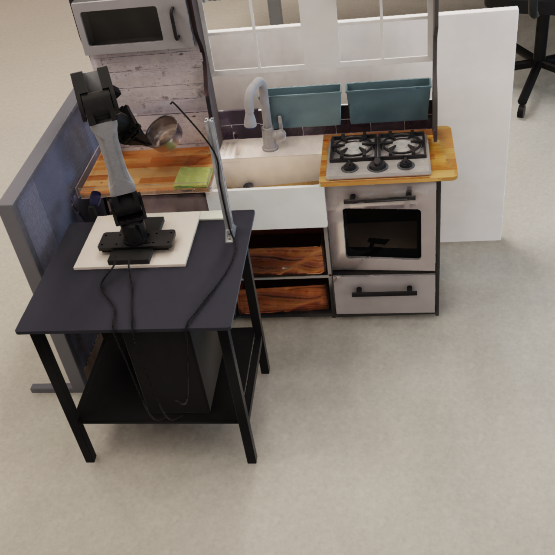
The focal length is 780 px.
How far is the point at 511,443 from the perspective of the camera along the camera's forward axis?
2075 millimetres

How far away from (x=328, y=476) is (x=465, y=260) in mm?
998

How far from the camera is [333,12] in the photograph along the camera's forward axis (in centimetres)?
215.5

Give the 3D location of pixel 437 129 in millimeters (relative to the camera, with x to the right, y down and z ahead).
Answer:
(484, -446, 2346)

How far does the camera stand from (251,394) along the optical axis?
2.10m

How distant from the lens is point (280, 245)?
2.56m

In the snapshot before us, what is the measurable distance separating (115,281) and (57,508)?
2.132 feet

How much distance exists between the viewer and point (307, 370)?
2372mm

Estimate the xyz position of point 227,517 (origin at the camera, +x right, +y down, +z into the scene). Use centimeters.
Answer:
(-12.8, 61.8, 200.3)

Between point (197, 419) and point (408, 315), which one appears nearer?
point (197, 419)

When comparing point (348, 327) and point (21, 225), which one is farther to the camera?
point (348, 327)

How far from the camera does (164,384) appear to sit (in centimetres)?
199.2

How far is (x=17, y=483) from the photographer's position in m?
2.17

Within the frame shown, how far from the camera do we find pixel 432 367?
2318 millimetres

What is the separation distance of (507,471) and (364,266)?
0.74 m

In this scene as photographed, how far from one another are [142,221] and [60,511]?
810 millimetres

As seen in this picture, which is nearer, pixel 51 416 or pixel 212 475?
pixel 212 475

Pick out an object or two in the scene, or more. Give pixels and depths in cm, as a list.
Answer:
- tap spout (253,86): 216.7 cm
- silver metal container (162,138): 232.6 cm
